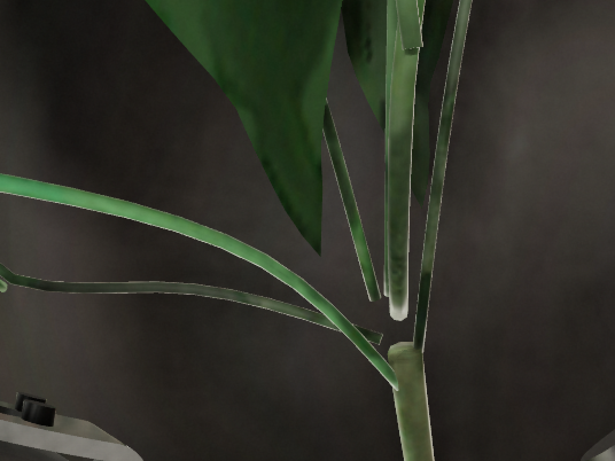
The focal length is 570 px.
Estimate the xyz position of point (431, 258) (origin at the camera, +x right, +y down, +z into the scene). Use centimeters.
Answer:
(1.4, 0.3, 6.1)

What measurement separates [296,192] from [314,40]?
1.3 centimetres

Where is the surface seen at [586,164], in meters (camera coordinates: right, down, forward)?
(0.057, -0.014, 0.106)

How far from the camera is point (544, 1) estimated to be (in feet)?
0.353

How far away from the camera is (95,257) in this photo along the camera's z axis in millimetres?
117

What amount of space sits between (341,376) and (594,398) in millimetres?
55

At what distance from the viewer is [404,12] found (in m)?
0.040

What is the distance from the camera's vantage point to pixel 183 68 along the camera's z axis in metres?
0.115

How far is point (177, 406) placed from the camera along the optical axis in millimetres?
115

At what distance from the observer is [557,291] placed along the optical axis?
10.7cm

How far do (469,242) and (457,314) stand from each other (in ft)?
0.048

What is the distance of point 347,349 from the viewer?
111 millimetres

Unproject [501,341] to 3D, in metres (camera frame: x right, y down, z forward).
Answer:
(0.039, 0.023, 0.108)

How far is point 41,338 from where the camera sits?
11.8 cm

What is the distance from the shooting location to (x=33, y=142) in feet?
0.390

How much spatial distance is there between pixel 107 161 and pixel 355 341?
0.258ft

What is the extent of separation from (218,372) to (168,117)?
53 mm
